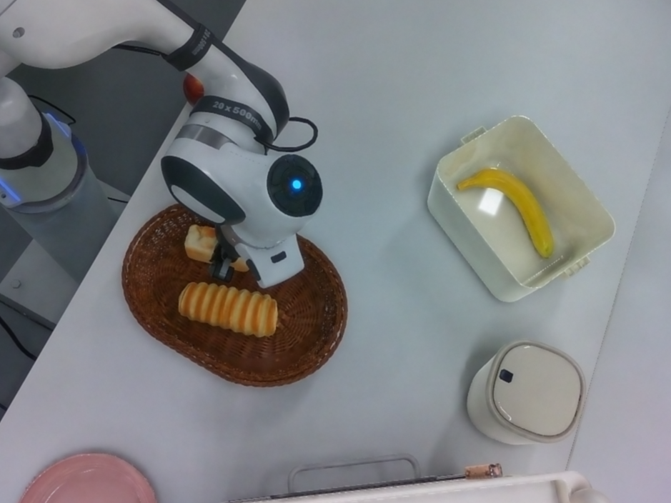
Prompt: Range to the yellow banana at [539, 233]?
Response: It's 112.1 cm away.

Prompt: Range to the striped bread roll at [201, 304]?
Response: It's 102.3 cm away.

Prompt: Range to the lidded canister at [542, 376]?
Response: It's 93.5 cm away.

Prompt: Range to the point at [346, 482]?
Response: It's 100.3 cm away.

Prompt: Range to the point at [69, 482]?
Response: It's 97.1 cm away.

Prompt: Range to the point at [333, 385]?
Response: It's 104.8 cm away.

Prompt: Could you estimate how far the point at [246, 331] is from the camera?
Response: Approximately 102.2 cm.

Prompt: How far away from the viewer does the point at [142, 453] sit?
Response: Approximately 99.5 cm.

